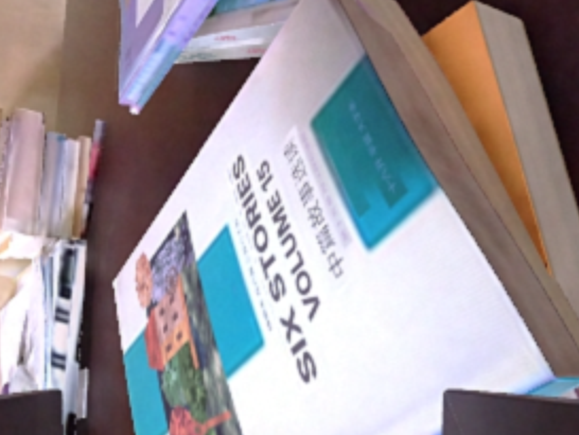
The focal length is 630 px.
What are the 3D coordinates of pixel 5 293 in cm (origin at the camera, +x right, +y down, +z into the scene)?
(-37.9, 10.0, 80.2)

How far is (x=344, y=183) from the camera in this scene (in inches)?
8.67

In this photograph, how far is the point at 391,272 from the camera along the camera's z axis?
202 millimetres

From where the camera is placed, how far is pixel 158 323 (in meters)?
0.329

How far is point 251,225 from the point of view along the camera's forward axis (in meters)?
0.265

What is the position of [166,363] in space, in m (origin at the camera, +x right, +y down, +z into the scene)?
(-0.063, 0.072, 0.316)

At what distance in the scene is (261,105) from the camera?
0.268m

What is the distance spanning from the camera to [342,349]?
21.8 centimetres

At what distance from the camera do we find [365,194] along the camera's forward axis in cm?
21.2

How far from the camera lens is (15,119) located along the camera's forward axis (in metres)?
0.663

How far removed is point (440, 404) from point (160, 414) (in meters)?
0.175

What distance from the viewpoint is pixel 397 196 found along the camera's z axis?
201 millimetres

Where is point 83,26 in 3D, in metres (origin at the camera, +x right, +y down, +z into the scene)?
(-0.292, -0.270, 0.831)
